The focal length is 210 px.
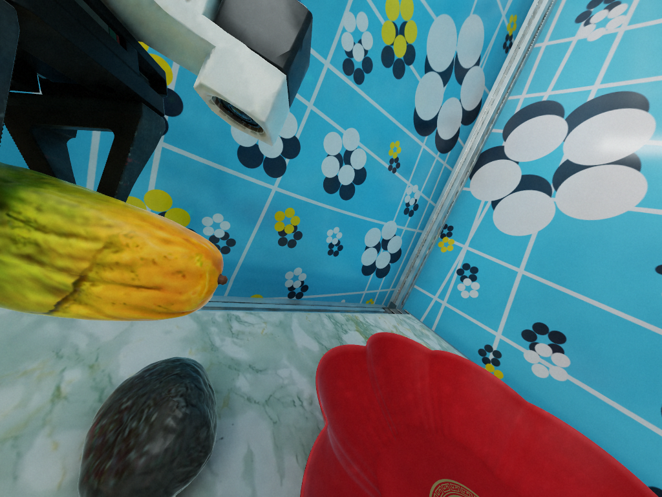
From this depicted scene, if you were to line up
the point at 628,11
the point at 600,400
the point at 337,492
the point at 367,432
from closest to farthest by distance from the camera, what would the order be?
the point at 337,492, the point at 367,432, the point at 600,400, the point at 628,11

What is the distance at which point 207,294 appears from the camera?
0.299 feet

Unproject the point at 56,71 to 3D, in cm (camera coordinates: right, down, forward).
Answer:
(-12.7, -8.2, 9.8)

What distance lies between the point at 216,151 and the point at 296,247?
0.192m

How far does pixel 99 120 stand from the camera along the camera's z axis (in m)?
0.105

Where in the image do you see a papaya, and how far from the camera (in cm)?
(66, 242), 7.1 cm

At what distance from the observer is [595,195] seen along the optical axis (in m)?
0.347

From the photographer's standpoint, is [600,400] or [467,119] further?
[467,119]

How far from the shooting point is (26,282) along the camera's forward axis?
0.232ft

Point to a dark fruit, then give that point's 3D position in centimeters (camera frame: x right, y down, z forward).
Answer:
[158,416], at (-8.5, 8.3, 10.5)

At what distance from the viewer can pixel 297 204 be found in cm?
36.6

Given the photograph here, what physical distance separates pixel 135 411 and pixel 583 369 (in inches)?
21.21

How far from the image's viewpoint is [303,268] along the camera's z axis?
421 mm

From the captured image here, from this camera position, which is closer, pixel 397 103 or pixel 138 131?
pixel 138 131

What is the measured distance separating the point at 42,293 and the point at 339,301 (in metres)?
0.464

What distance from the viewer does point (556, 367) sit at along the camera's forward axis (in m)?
0.344

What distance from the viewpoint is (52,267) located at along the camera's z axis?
2.82 inches

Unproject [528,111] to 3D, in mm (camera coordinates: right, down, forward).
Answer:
(408, -282, 438)

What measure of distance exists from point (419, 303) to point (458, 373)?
0.329 metres
